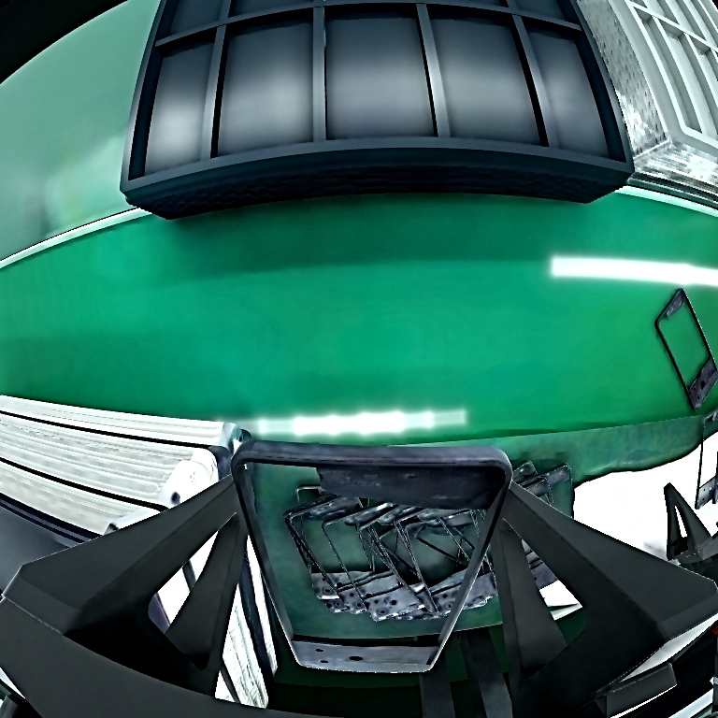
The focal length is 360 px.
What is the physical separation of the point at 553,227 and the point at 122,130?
54.7 centimetres

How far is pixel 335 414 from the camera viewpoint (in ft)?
1.226

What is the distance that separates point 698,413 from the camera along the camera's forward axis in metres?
0.356

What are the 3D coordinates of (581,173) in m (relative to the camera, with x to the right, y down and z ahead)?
(0.200, -0.167, 0.247)

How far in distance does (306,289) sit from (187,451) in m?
0.195

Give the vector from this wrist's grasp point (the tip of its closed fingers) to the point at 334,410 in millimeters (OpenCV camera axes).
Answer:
(-30, 14, 267)

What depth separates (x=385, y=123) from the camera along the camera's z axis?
253mm

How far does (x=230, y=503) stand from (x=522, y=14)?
455 millimetres

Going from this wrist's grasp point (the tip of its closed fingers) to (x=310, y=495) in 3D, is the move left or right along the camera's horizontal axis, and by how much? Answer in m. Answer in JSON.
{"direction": "left", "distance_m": 0.057}

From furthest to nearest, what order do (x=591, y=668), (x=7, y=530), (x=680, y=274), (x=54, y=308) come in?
(x=54, y=308) > (x=680, y=274) > (x=7, y=530) > (x=591, y=668)

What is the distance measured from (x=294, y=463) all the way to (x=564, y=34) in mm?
467

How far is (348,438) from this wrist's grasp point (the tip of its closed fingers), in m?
0.275

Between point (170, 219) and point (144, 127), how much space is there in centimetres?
11.2

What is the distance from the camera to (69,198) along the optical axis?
1.110 feet

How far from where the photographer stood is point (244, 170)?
0.840 feet

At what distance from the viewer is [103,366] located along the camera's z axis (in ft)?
1.244

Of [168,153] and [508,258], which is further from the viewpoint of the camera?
[508,258]

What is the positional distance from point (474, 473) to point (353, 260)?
297 millimetres

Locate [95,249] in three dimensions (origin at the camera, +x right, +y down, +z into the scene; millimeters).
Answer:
(-342, -143, 359)

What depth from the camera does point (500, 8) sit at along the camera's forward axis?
0.212 metres

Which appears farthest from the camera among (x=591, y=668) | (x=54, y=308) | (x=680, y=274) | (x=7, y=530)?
(x=54, y=308)

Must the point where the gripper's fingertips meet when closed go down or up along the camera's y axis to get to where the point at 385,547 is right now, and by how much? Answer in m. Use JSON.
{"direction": "down", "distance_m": 0.174}

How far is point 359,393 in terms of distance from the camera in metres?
0.370

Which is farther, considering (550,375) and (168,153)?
(550,375)

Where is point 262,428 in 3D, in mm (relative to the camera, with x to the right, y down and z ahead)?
(-107, 77, 379)

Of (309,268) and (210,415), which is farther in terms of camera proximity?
(210,415)

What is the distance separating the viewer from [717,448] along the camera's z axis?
34.5 centimetres
